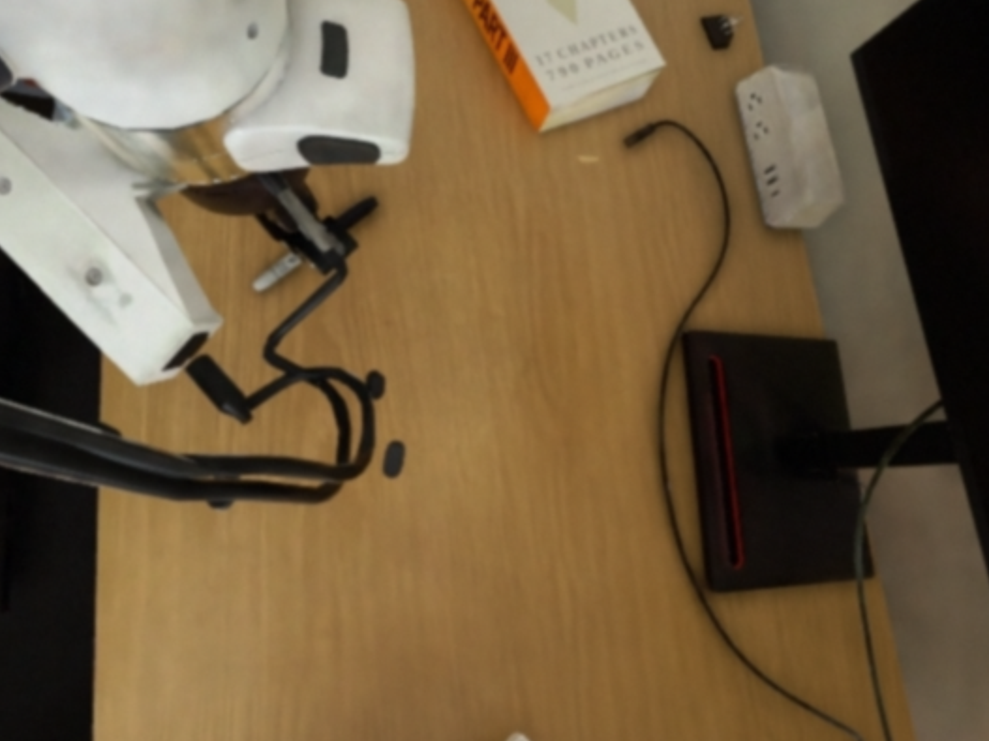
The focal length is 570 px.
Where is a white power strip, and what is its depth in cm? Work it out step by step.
Pixel: (798, 179)
Opposite edges: (771, 63), (810, 228)
Size in pixels = sqrt((810 - 771)^2 + (228 - 63)^2) = 170 px
Real size ≈ 19.7 cm
Distance = focal length * real size / size in pixels = 570 * 19.7 / 170 = 66.1 cm
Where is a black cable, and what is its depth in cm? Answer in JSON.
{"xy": [642, 136], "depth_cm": 63.8}
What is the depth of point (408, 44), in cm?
22.9
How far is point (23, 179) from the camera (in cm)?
21.9
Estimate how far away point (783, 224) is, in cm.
65.9
